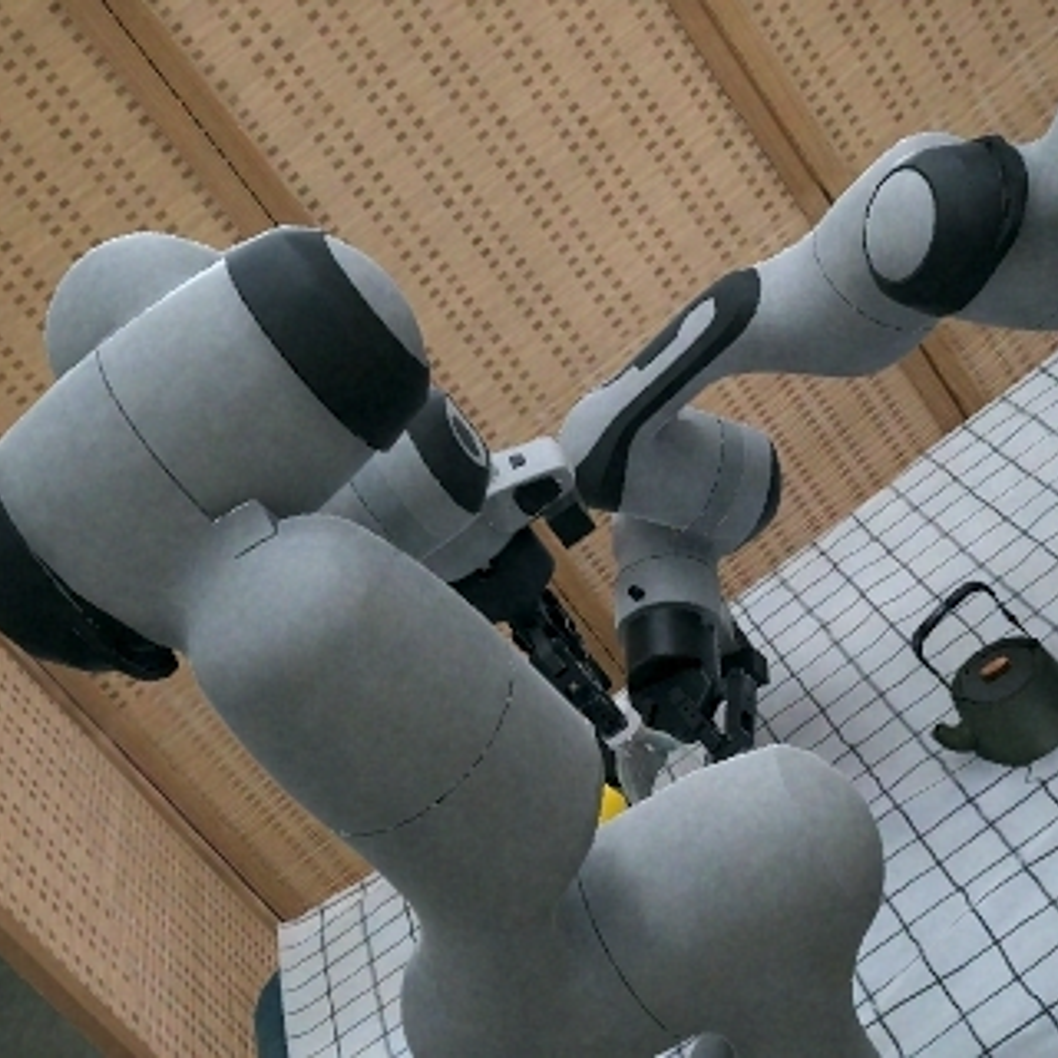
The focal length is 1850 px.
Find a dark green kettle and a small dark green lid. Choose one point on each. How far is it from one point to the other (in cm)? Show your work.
Dark green kettle: at (1043, 729), depth ~ 137.8 cm
Small dark green lid: at (996, 676), depth ~ 139.9 cm
Difference in the image plane ~ 4.8 cm
Depth difference = 139.9 - 137.8 = 2.1 cm
Total distance = sqrt(difference in the image plane**2 + depth difference**2) = sqrt(4.8**2 + 2.1**2) = 5.2 cm
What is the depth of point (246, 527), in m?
0.73
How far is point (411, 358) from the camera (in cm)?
74.9
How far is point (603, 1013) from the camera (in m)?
0.85
